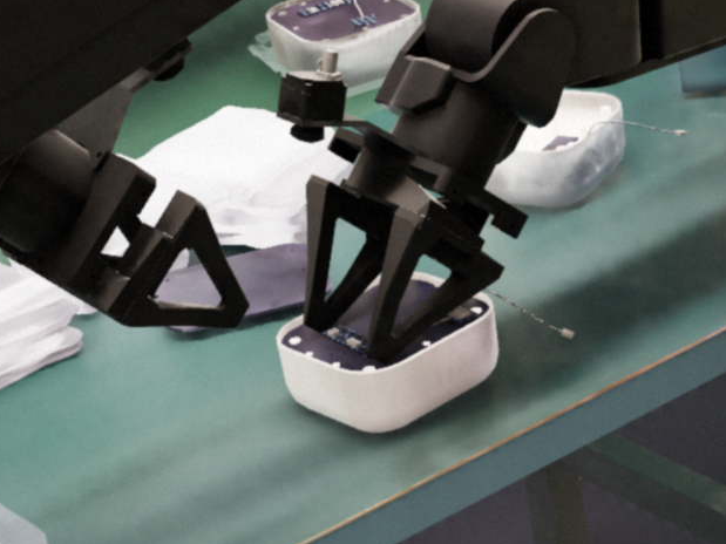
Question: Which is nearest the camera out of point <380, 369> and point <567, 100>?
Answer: point <380, 369>

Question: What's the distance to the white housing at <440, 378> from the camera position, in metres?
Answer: 1.4 m

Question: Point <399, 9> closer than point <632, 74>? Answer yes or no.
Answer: no

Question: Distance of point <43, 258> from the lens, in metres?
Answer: 1.3 m

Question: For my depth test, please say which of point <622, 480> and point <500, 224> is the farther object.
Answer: point <622, 480>

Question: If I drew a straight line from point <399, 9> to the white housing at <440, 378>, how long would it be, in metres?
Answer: 0.5 m

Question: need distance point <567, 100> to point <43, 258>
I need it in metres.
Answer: 0.5 m

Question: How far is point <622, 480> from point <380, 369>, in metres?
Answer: 1.2 m

